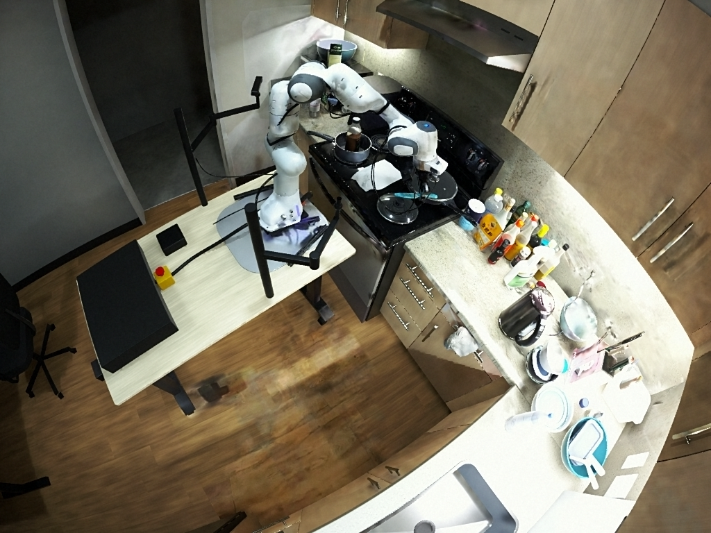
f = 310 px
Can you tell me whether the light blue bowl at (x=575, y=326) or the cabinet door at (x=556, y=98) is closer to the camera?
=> the cabinet door
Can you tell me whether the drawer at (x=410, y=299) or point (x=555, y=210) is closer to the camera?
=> point (x=555, y=210)
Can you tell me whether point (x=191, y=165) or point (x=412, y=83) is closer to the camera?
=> point (x=191, y=165)
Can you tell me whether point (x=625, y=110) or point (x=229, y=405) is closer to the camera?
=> point (x=625, y=110)
